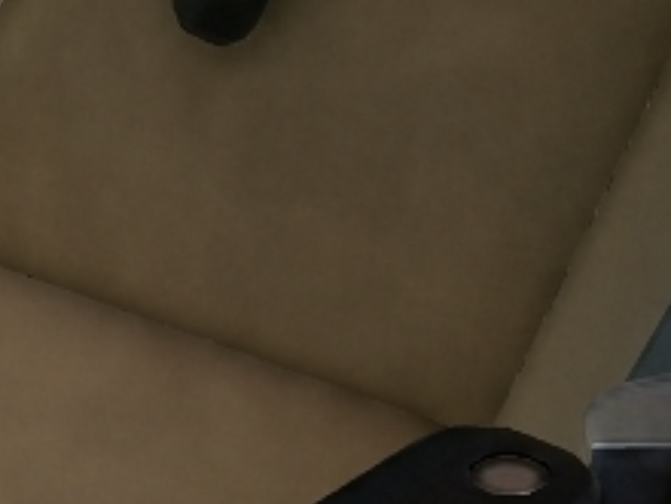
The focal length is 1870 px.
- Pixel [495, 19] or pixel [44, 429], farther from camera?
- Pixel [44, 429] is the farther one.
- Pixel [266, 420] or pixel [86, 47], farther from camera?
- Pixel [266, 420] is the farther one.
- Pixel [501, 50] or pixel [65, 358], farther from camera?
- Pixel [65, 358] is the farther one.
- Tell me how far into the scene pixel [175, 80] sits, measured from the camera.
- Somewhere near 534 millimeters.
